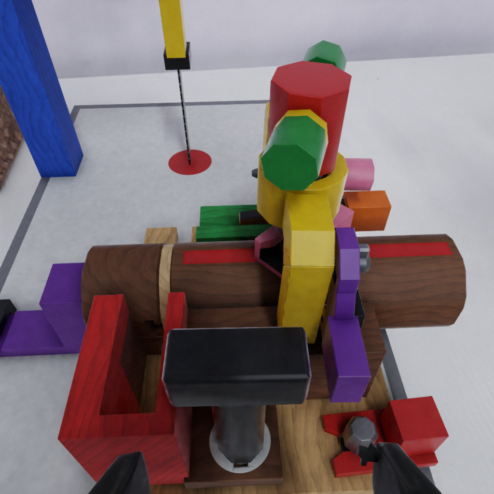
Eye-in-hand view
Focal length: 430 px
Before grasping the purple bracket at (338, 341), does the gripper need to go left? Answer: Nope
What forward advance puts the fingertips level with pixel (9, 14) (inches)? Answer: Around 8.4 inches
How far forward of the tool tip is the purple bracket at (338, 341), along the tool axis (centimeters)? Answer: Around 4.5 centimeters
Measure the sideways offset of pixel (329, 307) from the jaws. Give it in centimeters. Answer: 2.9 centimeters to the right
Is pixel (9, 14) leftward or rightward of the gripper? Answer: Left
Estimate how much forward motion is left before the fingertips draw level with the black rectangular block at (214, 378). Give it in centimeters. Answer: Around 2.7 centimeters
